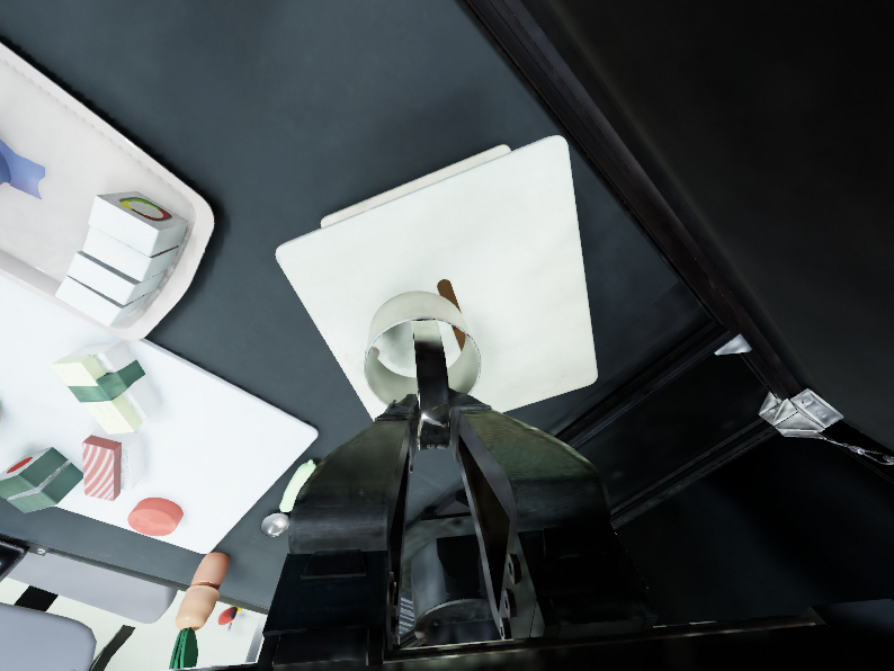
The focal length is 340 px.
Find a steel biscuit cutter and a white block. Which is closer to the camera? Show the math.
Steel biscuit cutter: pixel (386, 385), depth ≈ 18.1 cm
White block: pixel (117, 250), depth ≈ 22.9 cm
Compare the depths: 18.1 < 22.9
Answer: steel biscuit cutter
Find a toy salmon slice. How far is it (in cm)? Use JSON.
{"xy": [108, 472], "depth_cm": 32.5}
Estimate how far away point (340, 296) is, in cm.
18.4
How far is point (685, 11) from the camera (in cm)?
13.3
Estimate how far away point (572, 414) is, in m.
0.39
